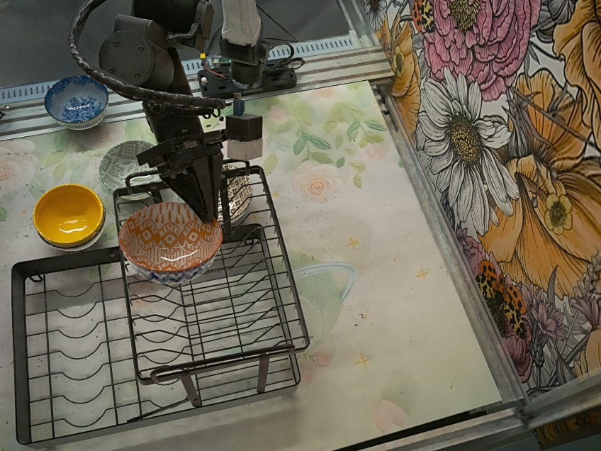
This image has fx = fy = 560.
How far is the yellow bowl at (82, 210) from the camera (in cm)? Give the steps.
Actual span ≈ 11.1 cm
Edges: (45, 238), (92, 191)
Span in the image = √((92 - 45)² + (238 - 191)²) = 66 px
Distance = focal length × actual span / span in the image = 560 × 11.1 / 66 = 94.2 cm
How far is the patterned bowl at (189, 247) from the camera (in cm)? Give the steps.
Actual span ≈ 11.7 cm
Edges: (125, 220), (211, 263)
Span in the image = √((211 - 125)² + (263 - 220)²) = 96 px
Distance = focal length × actual span / span in the image = 560 × 11.7 / 96 = 68.2 cm
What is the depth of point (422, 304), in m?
0.964
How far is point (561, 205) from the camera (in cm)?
75.8
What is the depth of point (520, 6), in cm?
75.5
